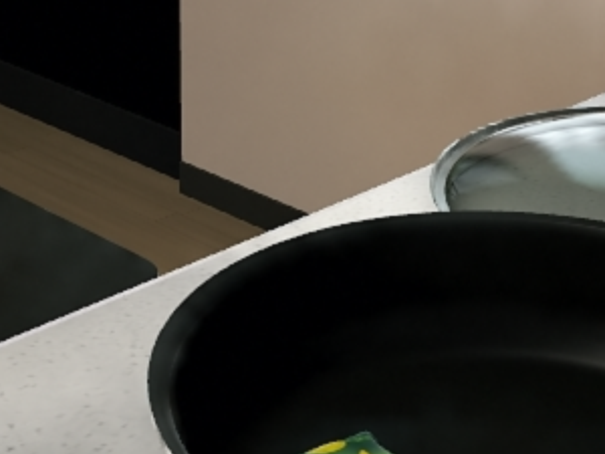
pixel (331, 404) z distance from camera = 0.61 m
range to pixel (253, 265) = 0.59 m
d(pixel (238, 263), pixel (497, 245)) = 0.12 m
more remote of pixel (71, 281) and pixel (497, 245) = Pixel (71, 281)
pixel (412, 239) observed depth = 0.64 m
